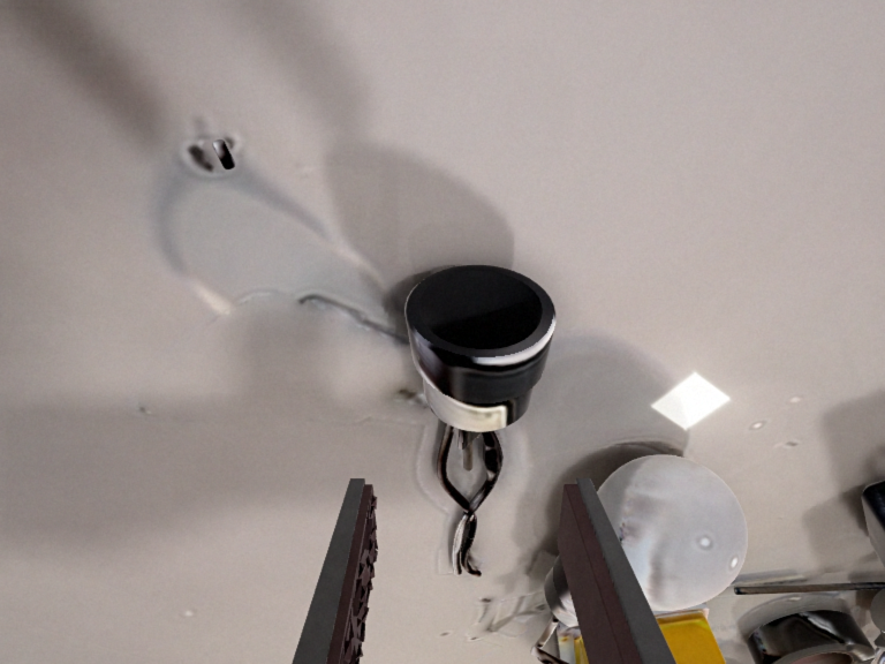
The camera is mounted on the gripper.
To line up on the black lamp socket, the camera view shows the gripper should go up.
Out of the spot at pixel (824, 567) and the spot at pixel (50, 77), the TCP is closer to the spot at pixel (50, 77).
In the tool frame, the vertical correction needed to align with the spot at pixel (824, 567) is 139 mm down.
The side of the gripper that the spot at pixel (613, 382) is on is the right.
